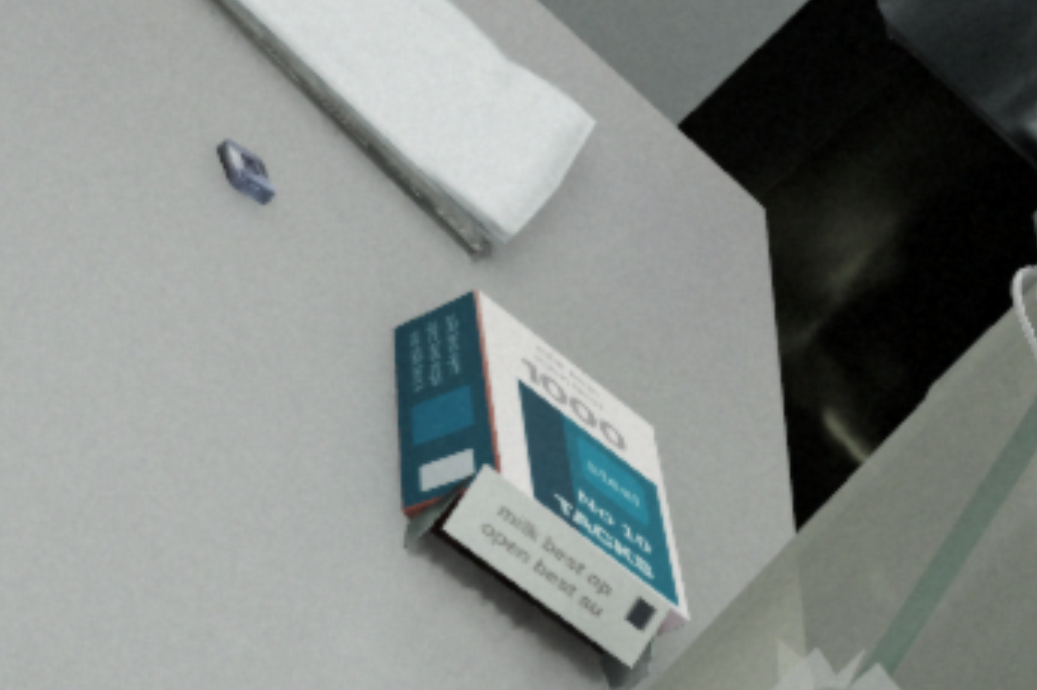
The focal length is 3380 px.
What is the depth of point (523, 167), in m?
0.978
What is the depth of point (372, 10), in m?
0.978
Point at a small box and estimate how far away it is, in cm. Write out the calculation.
Position in the image: (601, 525)
Edges: (394, 381), (687, 611)
Size in the image = √((687 − 394)² + (611 − 381)²) = 372 px
Actual size ≈ 9.1 cm
Distance = focal length × actual size ÷ size in the image = 3380 × 9.1 ÷ 372 = 82.7 cm
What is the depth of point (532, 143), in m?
1.000
